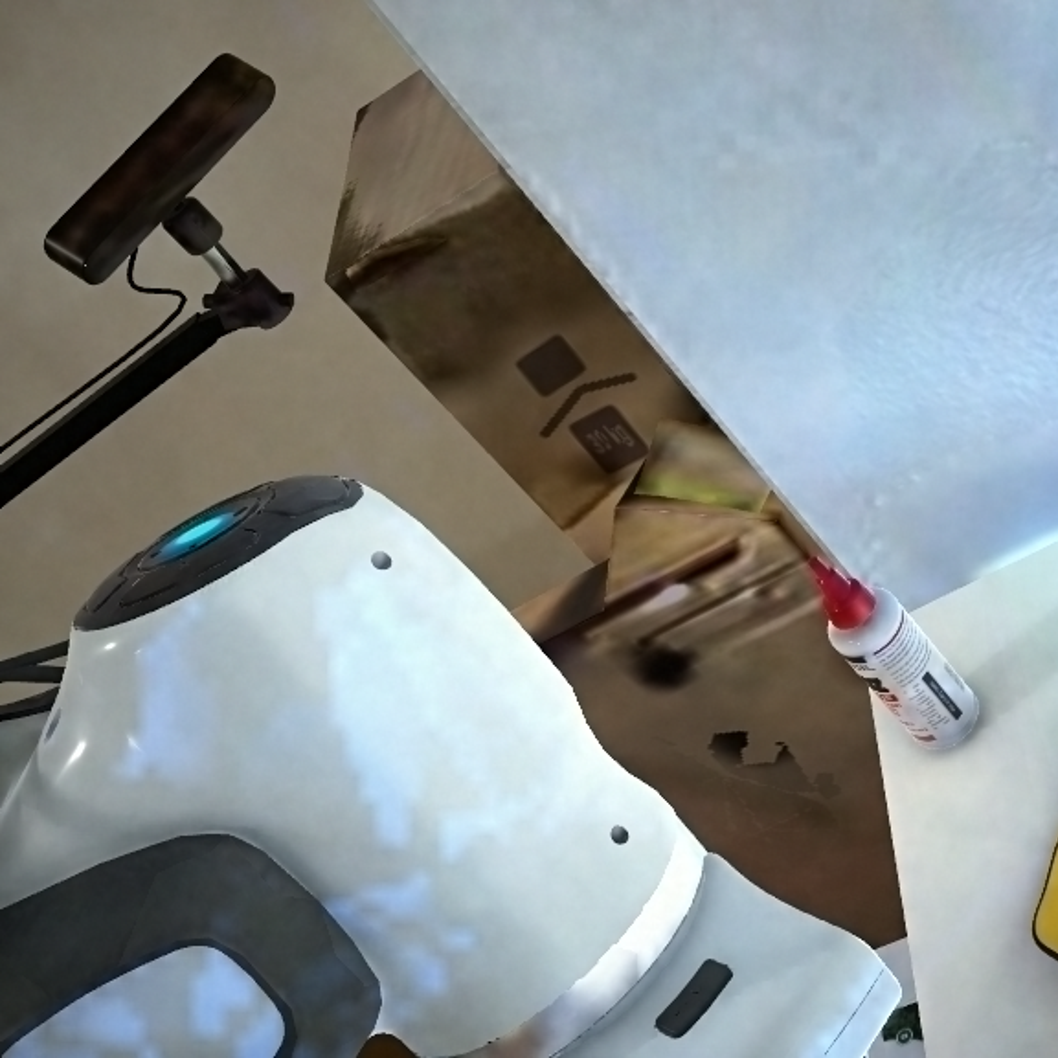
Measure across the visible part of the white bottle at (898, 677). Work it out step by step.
True size ≈ 4.0 cm
Edges: (876, 695), (934, 648)
Size in the image = sqrt((934 - 876)^2 + (695 - 648)^2) = 75 px
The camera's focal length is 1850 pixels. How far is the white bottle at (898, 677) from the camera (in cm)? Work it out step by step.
Depth = focal length * true size / size in the image = 1850 * 4.0 / 75 = 98.7 cm
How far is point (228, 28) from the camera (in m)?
1.803
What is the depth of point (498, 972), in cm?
42.4
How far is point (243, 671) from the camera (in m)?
0.399
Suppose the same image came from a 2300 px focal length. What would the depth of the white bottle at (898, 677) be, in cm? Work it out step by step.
Depth = focal length * true size / size in the image = 2300 * 4.0 / 75 = 122.7 cm
